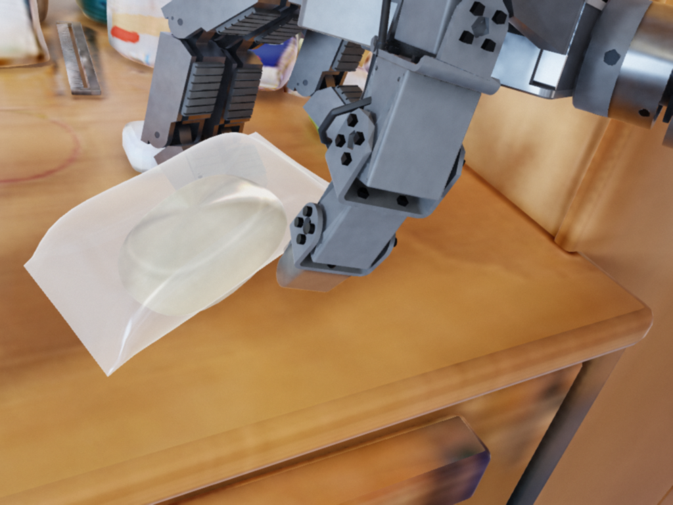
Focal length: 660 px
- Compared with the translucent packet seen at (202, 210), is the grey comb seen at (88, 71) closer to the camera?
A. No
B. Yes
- A
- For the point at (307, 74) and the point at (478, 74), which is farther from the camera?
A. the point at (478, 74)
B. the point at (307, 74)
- B
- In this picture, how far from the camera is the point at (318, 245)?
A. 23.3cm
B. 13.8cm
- A
